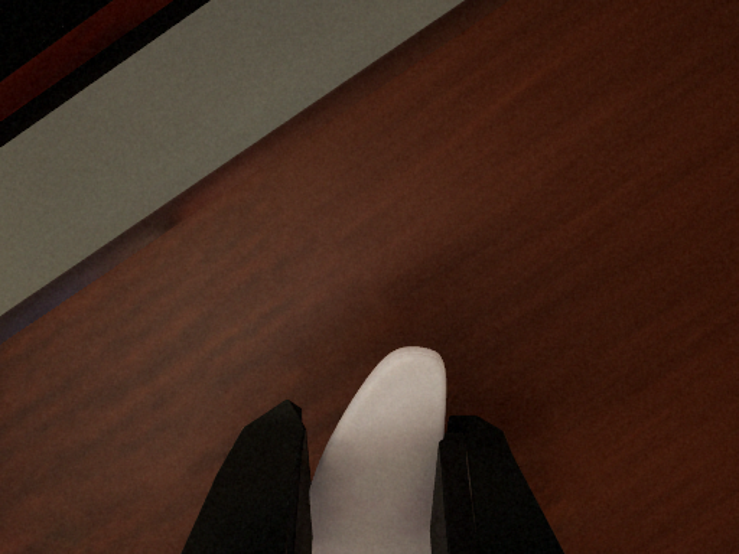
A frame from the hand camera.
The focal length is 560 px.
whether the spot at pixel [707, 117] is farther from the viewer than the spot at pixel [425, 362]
Yes

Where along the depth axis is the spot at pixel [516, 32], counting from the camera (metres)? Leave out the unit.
0.147

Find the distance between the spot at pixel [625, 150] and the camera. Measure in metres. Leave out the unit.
0.151

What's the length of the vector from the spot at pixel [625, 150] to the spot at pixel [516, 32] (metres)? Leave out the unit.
0.043

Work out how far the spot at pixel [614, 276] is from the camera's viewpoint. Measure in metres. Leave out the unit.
0.154

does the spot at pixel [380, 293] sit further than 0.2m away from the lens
No

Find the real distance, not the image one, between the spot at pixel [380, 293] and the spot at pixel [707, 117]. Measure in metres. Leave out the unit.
0.100

